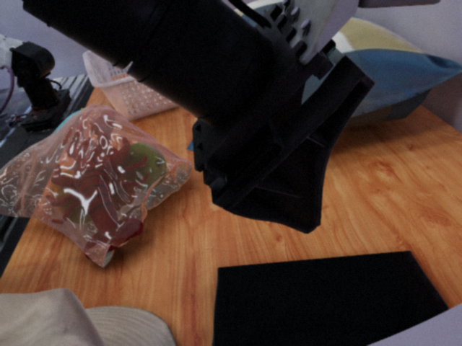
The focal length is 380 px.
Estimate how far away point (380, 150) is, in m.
0.60
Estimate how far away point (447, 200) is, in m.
0.48
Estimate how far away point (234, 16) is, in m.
0.18
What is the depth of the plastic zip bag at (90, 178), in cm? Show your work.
Real size ≈ 19.1 cm
Edges: (56, 229), (129, 122)
Size in pixels = √((129 - 56)² + (229 - 122)²) = 130 px
Depth = focal length × real size / size in pixels = 380 × 19.1 / 130 = 55.8 cm
